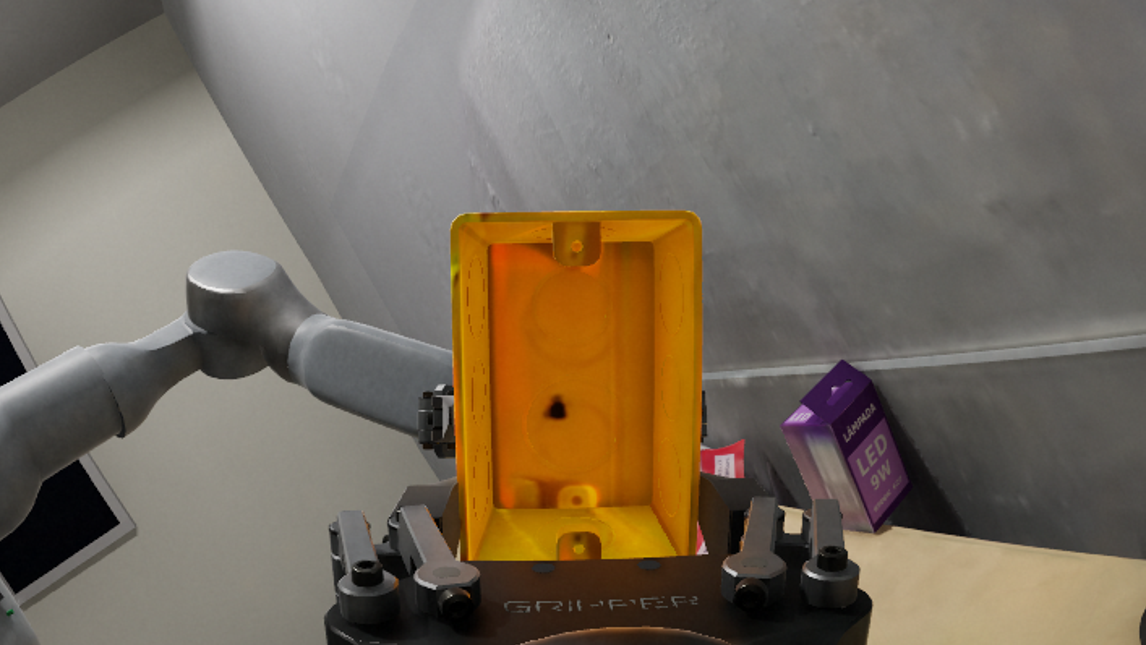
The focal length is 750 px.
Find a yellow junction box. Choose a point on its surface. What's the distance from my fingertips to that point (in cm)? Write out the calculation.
Where the fingertips would meet: at (576, 476), depth ≈ 22.8 cm
Yellow junction box: at (558, 303), depth ≈ 23.9 cm
Ahead = object depth − fingertip depth = 23.9 − 22.8 = 1.1 cm
Right of the fingertips ≈ -0.5 cm
Down from the fingertips ≈ -5.4 cm
Distance = √(ahead² + right² + down²) = √(1.1² + (-0.5)² + (-5.4)²) = 5.5 cm
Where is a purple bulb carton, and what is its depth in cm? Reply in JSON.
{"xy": [855, 472], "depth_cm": 50.5}
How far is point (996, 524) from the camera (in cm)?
46.3
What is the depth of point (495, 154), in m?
0.891
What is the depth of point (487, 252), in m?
0.239
